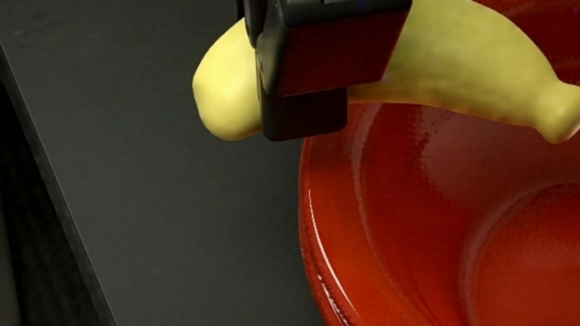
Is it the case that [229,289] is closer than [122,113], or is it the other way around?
[229,289]

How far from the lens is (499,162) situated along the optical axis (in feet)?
1.975

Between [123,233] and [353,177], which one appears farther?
[123,233]

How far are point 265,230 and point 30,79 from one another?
93 millimetres

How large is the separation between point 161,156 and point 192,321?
0.061m

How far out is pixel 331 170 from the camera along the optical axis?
1.802 ft

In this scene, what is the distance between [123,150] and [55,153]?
20mm

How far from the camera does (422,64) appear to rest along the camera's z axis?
1.705 ft

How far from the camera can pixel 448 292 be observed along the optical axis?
57.6cm

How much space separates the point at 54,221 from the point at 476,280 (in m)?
0.969

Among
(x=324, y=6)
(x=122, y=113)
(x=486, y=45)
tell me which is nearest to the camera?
(x=324, y=6)

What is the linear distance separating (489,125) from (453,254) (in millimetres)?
39

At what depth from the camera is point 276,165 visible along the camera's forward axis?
62.8 centimetres

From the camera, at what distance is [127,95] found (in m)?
0.645

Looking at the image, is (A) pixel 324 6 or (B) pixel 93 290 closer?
(A) pixel 324 6

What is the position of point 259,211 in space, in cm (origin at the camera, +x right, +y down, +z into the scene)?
(-0.9, 1.4, 61.7)

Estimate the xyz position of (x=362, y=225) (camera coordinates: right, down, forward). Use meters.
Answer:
(0.018, 0.016, 0.538)

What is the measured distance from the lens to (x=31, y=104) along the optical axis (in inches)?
25.31

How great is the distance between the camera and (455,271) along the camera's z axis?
58.6cm

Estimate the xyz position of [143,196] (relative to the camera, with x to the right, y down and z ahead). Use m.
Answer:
(-0.043, 0.010, 0.621)

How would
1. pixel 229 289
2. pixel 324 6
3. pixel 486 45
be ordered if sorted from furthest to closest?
pixel 229 289 → pixel 486 45 → pixel 324 6

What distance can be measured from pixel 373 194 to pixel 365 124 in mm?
21

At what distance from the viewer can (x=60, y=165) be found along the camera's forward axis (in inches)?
24.72
